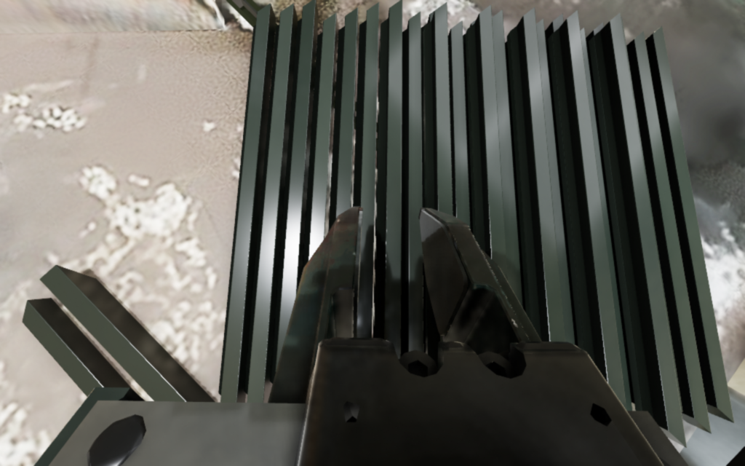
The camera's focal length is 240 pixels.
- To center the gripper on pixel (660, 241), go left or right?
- Looks like right.
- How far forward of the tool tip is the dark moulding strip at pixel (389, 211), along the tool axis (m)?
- 0.014 meters along the approach axis.
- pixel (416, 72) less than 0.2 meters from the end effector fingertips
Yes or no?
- yes
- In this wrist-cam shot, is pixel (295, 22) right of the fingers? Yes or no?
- no
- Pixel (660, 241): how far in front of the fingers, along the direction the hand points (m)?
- Still 0.017 meters.
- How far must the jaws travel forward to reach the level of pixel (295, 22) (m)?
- About 0.118 meters along the axis.
